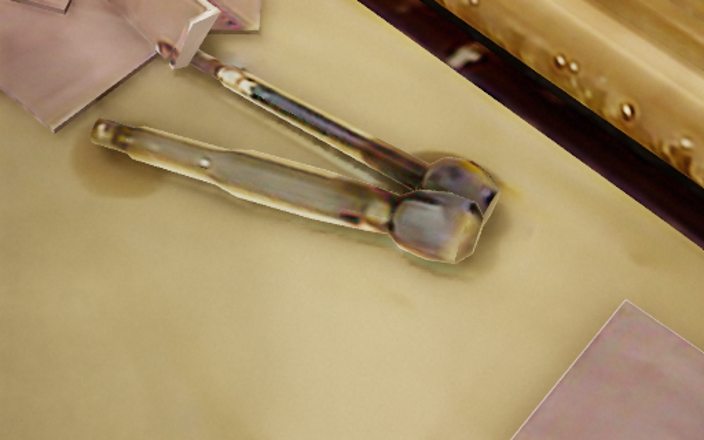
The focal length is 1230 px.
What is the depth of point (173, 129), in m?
0.490
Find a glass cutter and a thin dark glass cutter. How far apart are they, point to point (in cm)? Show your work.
Glass cutter: at (344, 197), depth ≈ 45.1 cm
Thin dark glass cutter: at (270, 98), depth ≈ 48.9 cm
Difference across the image ≈ 5.0 cm
Depth difference = 48.9 - 45.1 = 3.8 cm
Distance = √(difference across the image² + depth difference²) = √(5.0² + 3.8²) = 6.3 cm
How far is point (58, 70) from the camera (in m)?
0.497
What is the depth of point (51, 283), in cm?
44.3
